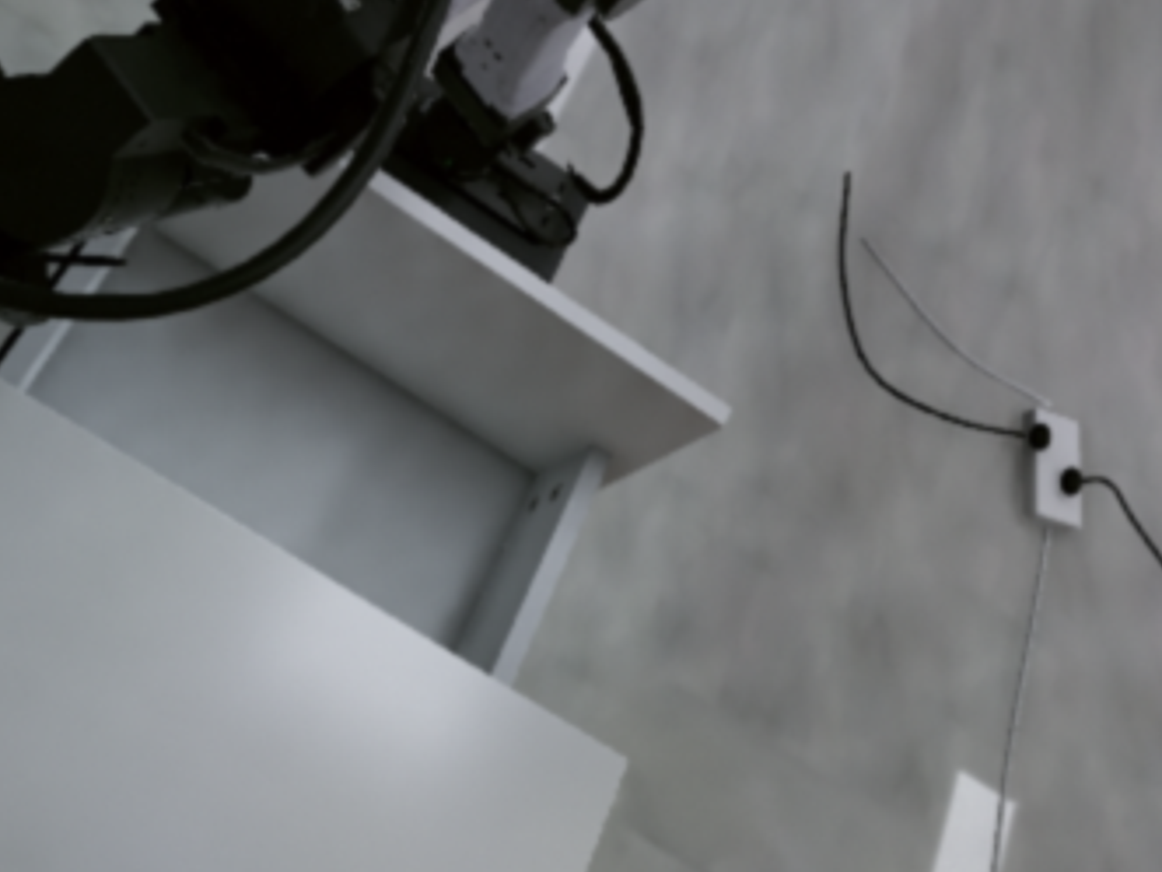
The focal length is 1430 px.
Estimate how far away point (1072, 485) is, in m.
1.932
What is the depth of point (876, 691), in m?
1.752
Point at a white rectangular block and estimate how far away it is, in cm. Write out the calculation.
Position in the image: (1051, 492)
Opposite edges: (1051, 414), (1051, 525)
Span in the image = 525 - 414 = 111 px
Physical span: about 15.9 cm
Depth = focal length * physical span / span in the image = 1430 * 15.9 / 111 = 204.8 cm
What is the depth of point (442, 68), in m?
0.967
